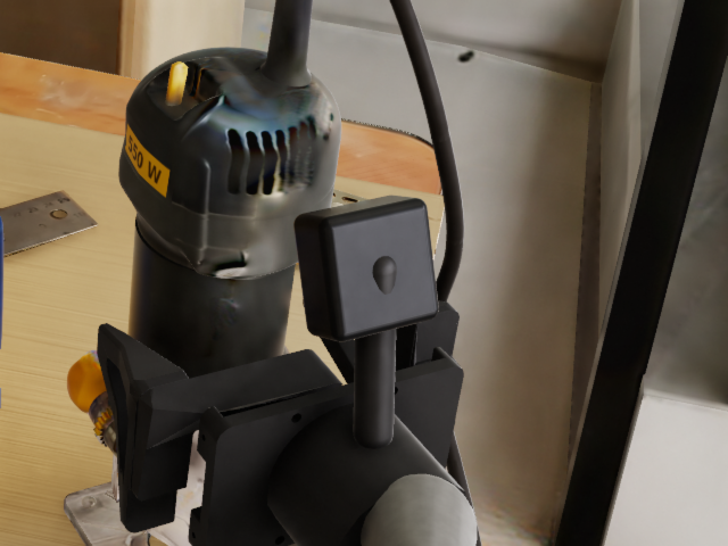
In terms of distance from the camera, does the steel try square at (x=30, y=218) exceed the black cord at (x=453, y=255)?

Yep

In terms of distance from the camera, does the spot at pixel (x=302, y=439) exceed the spot at pixel (x=42, y=80)?

Nope

In terms of distance from the camera, does the spot at pixel (x=456, y=522) exceed the spot at pixel (x=116, y=172)?

Nope

Give me the depth of the spot at pixel (x=267, y=114). A rough figure will do. Reply in plain English.

The spot at pixel (x=267, y=114) sits 66 centimetres from the camera.

What is the distance between the camera and the spot at pixel (x=237, y=288)? A rough figure will do. Reply in plain English.

The camera sees the spot at pixel (x=237, y=288) at a depth of 69 centimetres.

In this photo, does the spot at pixel (x=188, y=393) lie less than 100 centimetres from the point the shot was taken from?

Yep

